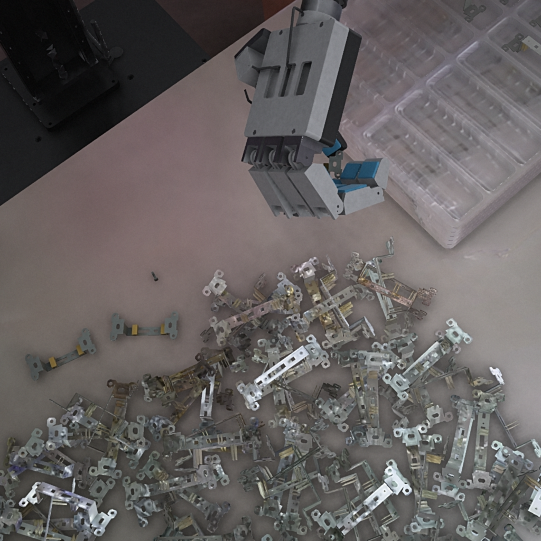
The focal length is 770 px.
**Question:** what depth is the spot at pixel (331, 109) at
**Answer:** 722 millimetres

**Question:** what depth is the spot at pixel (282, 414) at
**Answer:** 850 millimetres

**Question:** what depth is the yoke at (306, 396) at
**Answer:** 832 millimetres

